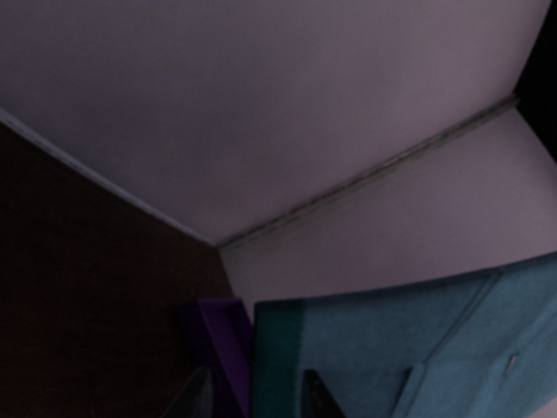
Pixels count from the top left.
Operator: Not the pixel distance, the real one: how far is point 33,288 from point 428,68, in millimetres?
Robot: 669 millimetres.
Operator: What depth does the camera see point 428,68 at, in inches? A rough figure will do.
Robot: 22 inches.
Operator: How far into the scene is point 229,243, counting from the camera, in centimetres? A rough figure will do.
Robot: 88 centimetres.
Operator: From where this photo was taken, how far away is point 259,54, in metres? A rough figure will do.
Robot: 0.40 metres.
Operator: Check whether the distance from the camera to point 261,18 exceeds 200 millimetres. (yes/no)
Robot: Yes.
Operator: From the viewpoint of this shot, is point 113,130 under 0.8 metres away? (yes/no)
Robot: Yes.
